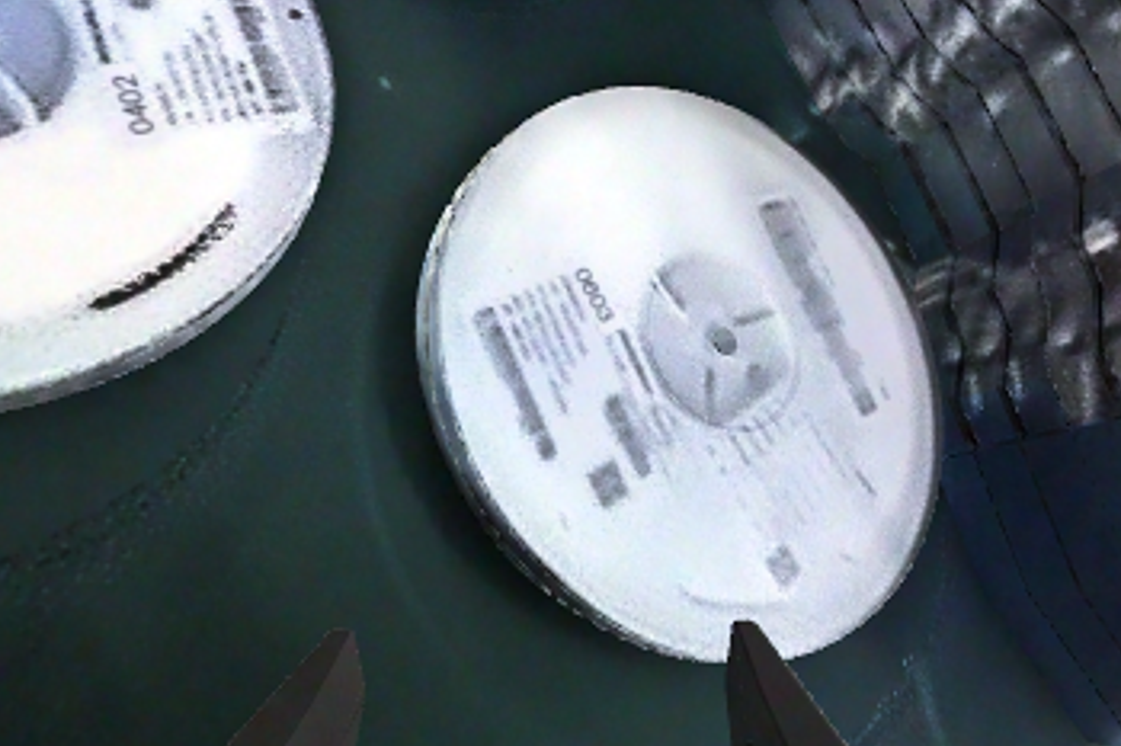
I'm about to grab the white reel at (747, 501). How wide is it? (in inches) 6.8 inches
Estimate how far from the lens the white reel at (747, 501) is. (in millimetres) 221 millimetres
